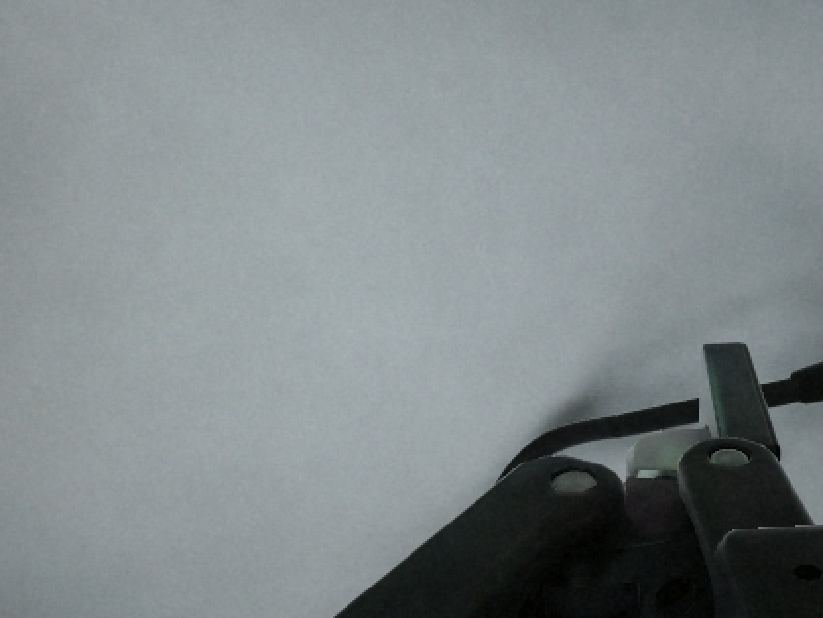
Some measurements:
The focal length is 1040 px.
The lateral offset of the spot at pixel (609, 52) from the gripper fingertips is thirty-three millimetres to the left.
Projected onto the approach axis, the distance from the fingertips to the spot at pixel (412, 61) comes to eighty-six millimetres.
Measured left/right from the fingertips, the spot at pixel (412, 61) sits seventy-eight millimetres to the left.
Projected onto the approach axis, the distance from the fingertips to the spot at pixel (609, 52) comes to eighty-six millimetres.
